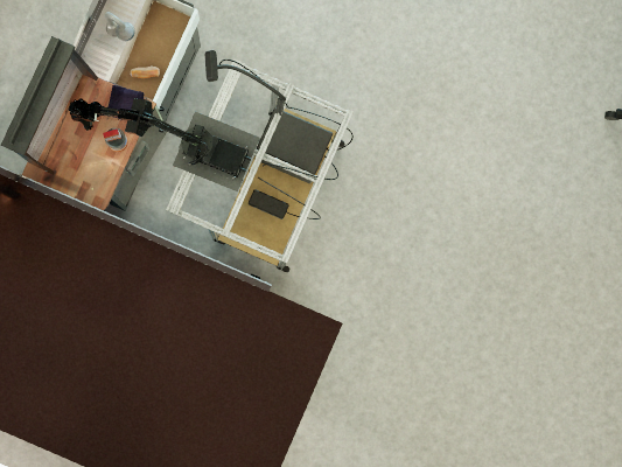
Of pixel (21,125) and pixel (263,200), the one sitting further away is pixel (263,200).
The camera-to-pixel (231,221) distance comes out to 3.35 m.
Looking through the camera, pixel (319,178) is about 3.37 m away.
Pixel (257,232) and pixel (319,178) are 0.49 m apart.
